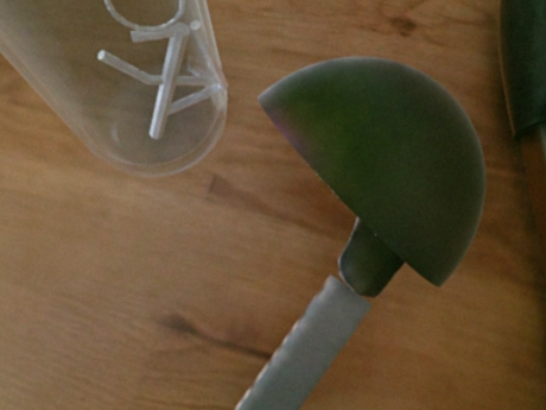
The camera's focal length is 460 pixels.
**Tell me the distance from the viewpoint to the ladle at <350, 111>. In millimeters, please. Return JSON.**
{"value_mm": 105}

**camera to point <357, 79> distance pls
In millimeters, please. Return JSON.**
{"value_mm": 112}

**Tell me how far into the scene point <429, 258> sits, measured from the camera. In millimeters, please. Return JSON.**
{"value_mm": 108}

**What is the distance between the camera and point <408, 127> in millimeters? Return JSON.**
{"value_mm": 104}

